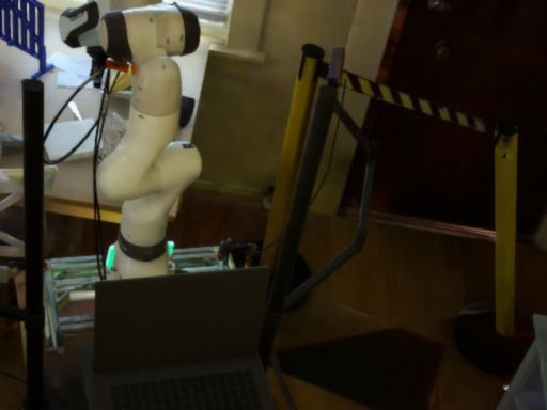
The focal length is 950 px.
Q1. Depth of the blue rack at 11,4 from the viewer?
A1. 2.93 m

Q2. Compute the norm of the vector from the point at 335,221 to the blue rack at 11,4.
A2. 1.56 m

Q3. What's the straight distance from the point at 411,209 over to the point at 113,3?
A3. 2.04 m

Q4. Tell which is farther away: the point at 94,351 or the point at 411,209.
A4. the point at 411,209

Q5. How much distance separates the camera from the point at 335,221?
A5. 3.85 m

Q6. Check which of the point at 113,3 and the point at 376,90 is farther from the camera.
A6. the point at 376,90

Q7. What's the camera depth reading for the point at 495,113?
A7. 3.54 m

